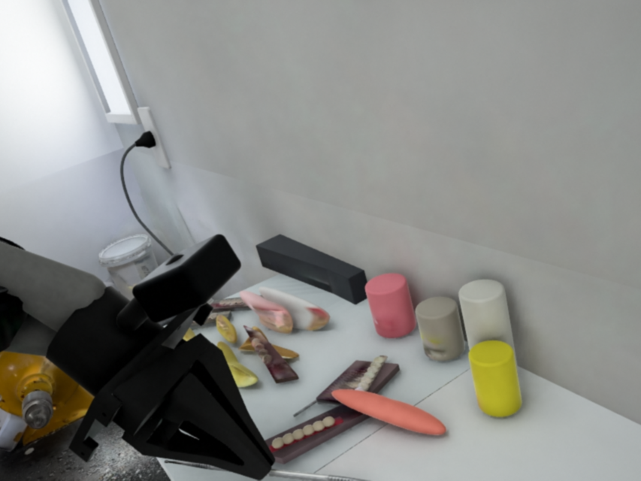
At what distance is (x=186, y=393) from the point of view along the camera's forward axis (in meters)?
0.317

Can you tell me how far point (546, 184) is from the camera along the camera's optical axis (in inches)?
13.07

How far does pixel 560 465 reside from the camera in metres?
0.333

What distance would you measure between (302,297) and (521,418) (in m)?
0.284

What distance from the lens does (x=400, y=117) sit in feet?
1.377

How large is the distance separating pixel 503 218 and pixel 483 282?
51 mm

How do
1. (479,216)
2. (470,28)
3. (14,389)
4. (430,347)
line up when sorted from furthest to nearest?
(14,389)
(430,347)
(479,216)
(470,28)

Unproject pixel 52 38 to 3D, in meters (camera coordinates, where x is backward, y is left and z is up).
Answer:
(-1.255, 0.594, 0.448)

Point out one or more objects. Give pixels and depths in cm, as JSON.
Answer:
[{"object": "steel motor chuck", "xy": [40, 416], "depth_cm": 76.2}, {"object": "grey-beige pot", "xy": [439, 317], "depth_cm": 43.2}, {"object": "yellow pot", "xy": [495, 391], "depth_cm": 36.9}, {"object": "pink tub", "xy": [385, 298], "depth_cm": 47.8}]

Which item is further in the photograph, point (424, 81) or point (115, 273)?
point (115, 273)

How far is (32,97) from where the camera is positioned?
1256 mm

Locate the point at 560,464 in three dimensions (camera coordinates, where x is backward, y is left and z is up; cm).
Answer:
(-33.4, -13.7, -12.8)

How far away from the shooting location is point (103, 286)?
34.4cm

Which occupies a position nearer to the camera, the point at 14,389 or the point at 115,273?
the point at 14,389

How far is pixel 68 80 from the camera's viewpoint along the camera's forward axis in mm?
1287

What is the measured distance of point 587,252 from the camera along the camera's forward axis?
32.8 cm

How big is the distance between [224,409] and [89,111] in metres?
1.164

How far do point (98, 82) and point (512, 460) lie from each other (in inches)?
48.63
